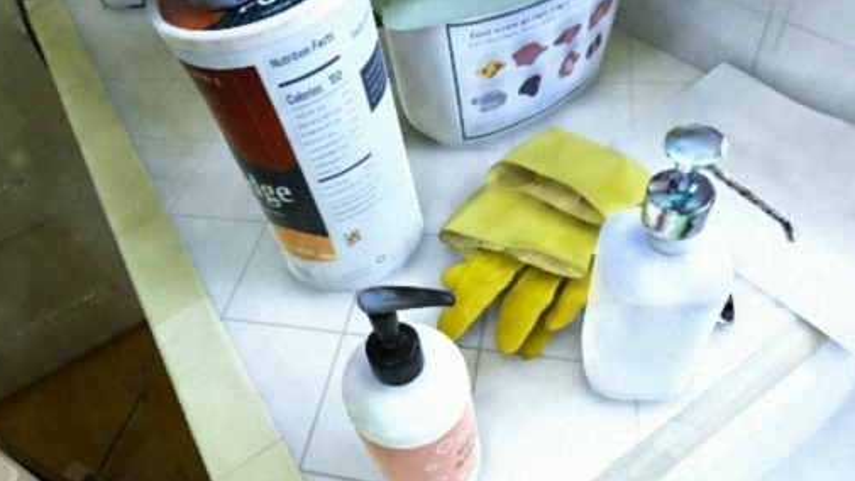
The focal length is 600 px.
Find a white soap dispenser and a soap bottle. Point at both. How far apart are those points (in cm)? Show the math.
White soap dispenser: at (664, 339), depth ≈ 33.4 cm
Soap bottle: at (429, 451), depth ≈ 30.4 cm
Offset across the image ≈ 14.2 cm
Depth offset = 33.4 − 30.4 = 3.0 cm
Total distance = √(offset across the image² + depth offset²) = √(14.2² + 3.0²) = 14.5 cm
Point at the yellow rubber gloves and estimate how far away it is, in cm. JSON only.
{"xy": [547, 224], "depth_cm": 45.9}
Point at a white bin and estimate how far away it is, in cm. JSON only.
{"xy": [481, 36], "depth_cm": 48.4}
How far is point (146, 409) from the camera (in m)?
1.495
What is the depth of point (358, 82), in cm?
36.9
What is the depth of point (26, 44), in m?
1.014
